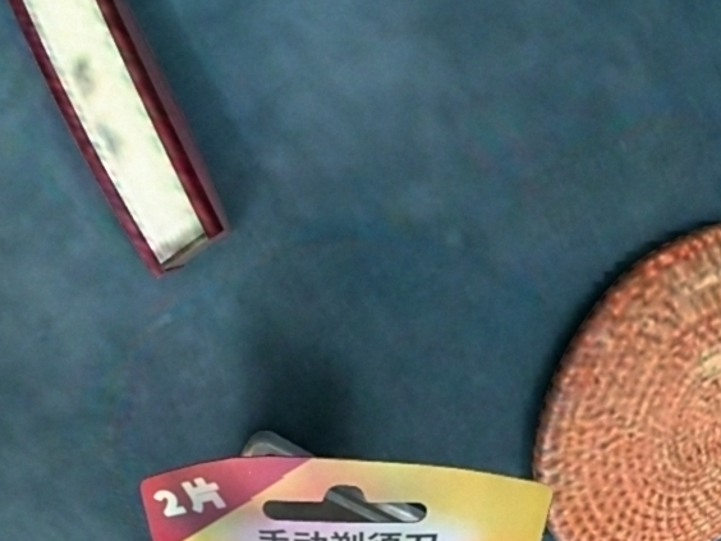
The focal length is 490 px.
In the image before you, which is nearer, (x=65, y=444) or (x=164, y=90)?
(x=164, y=90)

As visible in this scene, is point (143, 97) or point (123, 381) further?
point (123, 381)

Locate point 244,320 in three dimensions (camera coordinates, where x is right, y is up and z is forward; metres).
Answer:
(-0.037, -0.016, 0.154)

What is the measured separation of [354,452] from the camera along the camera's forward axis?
16.2 centimetres

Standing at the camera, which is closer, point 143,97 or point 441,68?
point 143,97

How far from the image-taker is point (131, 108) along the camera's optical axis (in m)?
0.12

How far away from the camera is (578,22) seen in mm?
139

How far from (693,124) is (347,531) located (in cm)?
17.4

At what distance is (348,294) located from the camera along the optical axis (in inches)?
6.02

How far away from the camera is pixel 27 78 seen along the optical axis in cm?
13.7

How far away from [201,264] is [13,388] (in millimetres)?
99

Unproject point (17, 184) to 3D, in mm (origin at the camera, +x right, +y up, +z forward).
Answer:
(-122, 34, 144)

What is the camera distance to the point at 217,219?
0.388 feet

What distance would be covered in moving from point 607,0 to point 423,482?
0.533 feet

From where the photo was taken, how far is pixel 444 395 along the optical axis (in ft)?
0.52

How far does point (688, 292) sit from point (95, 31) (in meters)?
0.21

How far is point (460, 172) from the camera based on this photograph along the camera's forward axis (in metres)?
0.15

